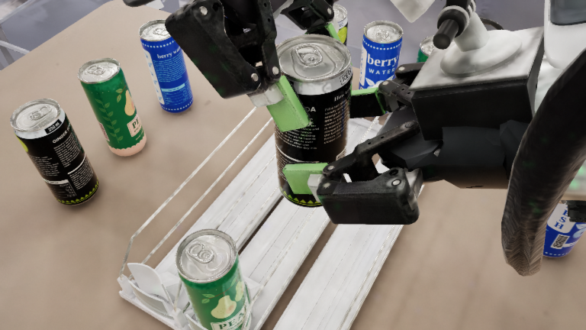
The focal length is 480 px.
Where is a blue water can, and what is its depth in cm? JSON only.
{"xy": [168, 77], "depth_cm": 68.4}
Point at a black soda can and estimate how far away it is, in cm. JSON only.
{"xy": [33, 133], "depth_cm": 52.4}
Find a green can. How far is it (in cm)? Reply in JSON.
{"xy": [216, 284], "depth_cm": 39.2}
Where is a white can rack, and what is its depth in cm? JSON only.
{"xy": [150, 284], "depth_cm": 50.5}
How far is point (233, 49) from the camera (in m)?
0.272
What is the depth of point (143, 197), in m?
0.628
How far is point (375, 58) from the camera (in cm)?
64.0
